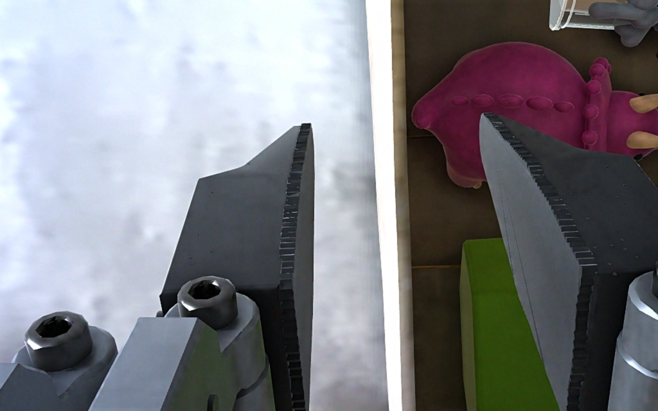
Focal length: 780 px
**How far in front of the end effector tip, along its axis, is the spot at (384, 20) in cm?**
4.1 centimetres.

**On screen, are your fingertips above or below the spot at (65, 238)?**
Above.

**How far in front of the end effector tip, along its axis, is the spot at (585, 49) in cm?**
9.5 centimetres.

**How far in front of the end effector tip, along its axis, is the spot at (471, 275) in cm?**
3.4 centimetres.

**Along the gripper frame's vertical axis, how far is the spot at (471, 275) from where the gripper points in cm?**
Down: 5.1 centimetres.

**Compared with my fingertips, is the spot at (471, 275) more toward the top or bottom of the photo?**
Bottom.

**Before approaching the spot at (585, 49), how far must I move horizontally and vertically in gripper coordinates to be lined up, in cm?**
Right: 6.2 centimetres; down: 1.4 centimetres.

